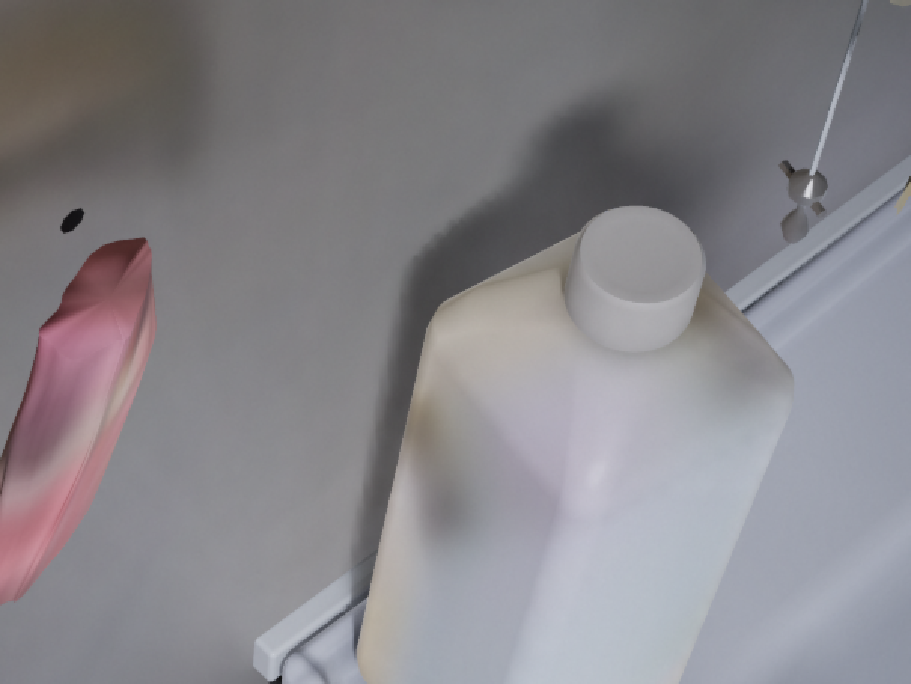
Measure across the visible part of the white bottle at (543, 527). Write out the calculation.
Actual size ≈ 10.7 cm
Edges: (396, 467), (713, 597)
Size in pixels = √((713 − 396)² + (597 − 467)²) = 343 px
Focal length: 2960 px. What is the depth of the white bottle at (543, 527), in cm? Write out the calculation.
Distance = focal length × actual size / size in pixels = 2960 × 10.7 / 343 = 92.3 cm
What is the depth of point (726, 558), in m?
0.90
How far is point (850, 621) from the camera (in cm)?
104.9
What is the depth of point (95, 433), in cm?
57.5
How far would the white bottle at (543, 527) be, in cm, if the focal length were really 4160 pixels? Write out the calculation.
Distance = focal length × actual size / size in pixels = 4160 × 10.7 / 343 = 129.8 cm
